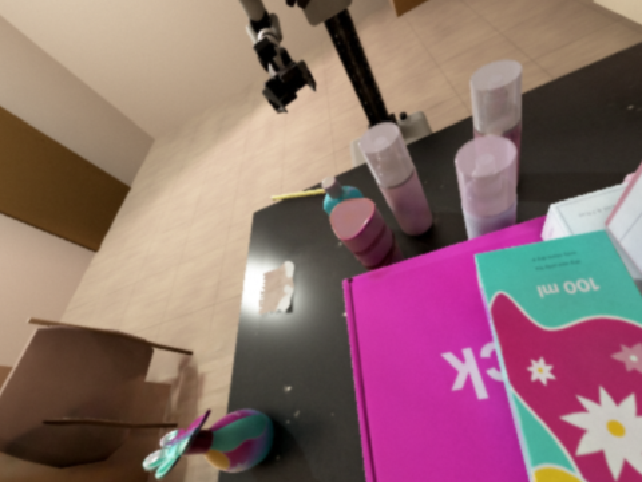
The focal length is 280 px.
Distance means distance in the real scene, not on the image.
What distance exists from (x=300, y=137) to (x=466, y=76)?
134.5 cm

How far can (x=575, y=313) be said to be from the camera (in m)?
0.113

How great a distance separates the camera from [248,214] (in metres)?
2.199

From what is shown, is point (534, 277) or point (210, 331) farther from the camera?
point (210, 331)

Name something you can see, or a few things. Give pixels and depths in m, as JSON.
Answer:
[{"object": "colorful printed box", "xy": [567, 327], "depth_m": 0.112}, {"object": "pink spray bottle", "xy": [415, 217], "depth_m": 0.376}]

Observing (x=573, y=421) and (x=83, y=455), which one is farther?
(x=83, y=455)

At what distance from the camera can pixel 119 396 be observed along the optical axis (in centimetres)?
142.0

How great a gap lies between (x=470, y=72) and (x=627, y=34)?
0.807 m

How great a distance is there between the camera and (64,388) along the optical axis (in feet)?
4.212

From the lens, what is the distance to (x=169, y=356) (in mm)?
1835

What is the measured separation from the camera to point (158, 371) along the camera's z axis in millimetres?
1817

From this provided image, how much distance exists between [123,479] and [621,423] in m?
1.885

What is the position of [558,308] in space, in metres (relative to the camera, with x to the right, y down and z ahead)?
(0.116, 0.033, 0.117)

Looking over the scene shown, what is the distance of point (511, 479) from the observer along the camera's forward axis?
0.553 ft

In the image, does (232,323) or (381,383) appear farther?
(232,323)

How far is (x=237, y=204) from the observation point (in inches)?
92.78

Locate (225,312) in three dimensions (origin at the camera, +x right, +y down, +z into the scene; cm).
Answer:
(-53.3, 42.5, 177.7)

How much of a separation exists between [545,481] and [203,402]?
171.7cm
